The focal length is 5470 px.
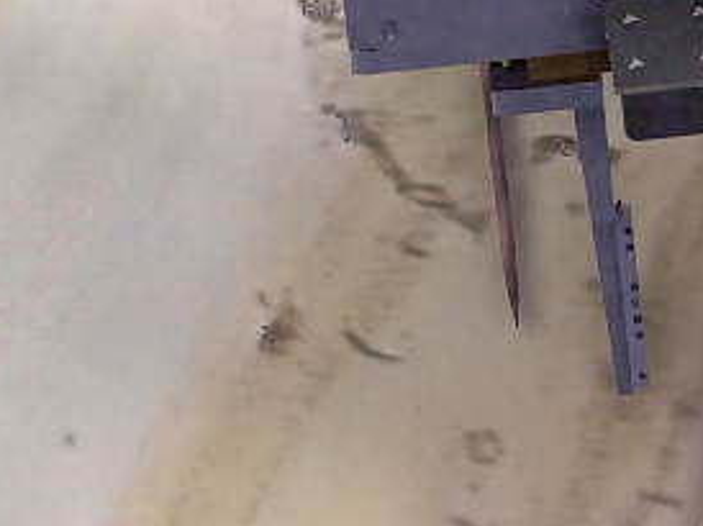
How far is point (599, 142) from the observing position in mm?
1283

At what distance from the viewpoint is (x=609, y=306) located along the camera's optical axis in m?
1.299

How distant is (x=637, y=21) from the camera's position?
124.7 centimetres

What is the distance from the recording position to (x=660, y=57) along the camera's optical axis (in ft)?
4.064

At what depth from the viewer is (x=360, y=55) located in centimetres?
126.4

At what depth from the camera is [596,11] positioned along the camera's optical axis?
1.261 metres

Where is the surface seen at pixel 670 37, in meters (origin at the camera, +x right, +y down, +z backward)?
(0.073, -0.051, -1.244)

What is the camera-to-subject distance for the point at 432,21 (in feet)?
4.141

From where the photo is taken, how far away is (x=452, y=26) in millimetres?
1262
